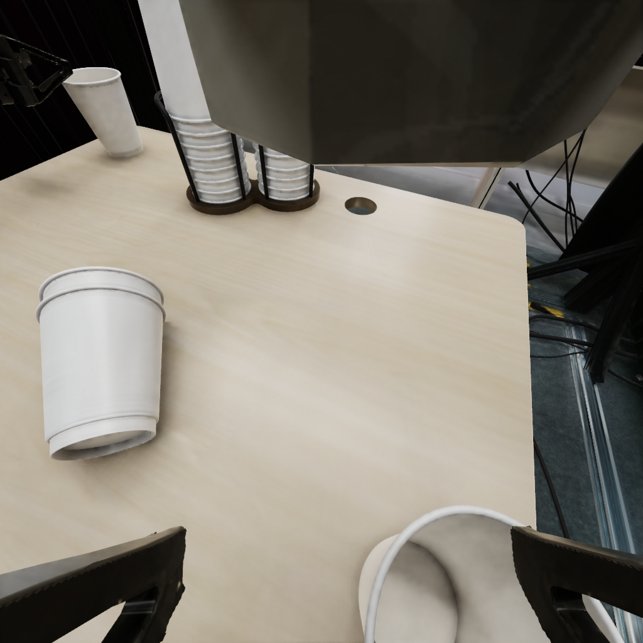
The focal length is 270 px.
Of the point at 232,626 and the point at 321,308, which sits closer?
the point at 232,626

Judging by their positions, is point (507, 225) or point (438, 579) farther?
point (507, 225)

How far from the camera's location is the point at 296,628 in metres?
0.166

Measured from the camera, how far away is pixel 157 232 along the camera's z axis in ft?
1.258

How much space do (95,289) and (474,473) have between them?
0.329 meters

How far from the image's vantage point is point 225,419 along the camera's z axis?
23.7 centimetres

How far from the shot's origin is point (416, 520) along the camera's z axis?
11.0 centimetres

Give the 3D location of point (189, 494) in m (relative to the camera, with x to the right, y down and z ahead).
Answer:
(-0.098, 0.128, 0.204)

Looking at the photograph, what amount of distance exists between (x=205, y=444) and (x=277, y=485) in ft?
0.222

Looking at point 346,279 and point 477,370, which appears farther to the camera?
point 346,279

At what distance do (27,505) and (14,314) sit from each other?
20.5cm

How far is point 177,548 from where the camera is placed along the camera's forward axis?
7.1 centimetres

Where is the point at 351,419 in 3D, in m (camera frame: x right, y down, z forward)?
(0.026, 0.086, 0.241)

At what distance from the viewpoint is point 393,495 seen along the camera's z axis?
0.685 ft

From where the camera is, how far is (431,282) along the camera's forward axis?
13.56 inches

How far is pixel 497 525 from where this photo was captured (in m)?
0.115

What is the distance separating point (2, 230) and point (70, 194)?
10.3cm
